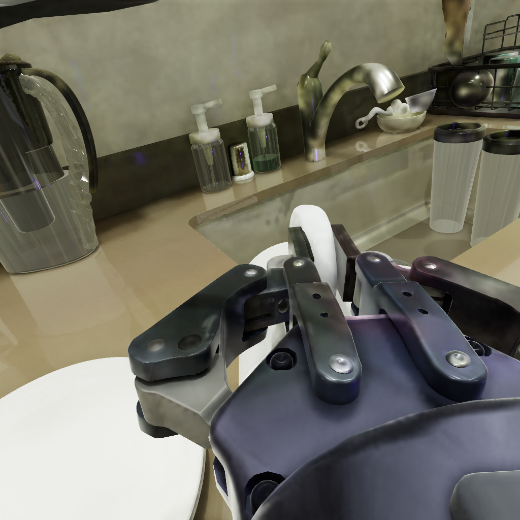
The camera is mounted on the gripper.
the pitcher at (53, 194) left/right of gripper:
Left.
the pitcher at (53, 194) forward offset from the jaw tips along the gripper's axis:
32 cm.
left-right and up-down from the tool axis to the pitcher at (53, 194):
Left by 30 cm, down by 6 cm.
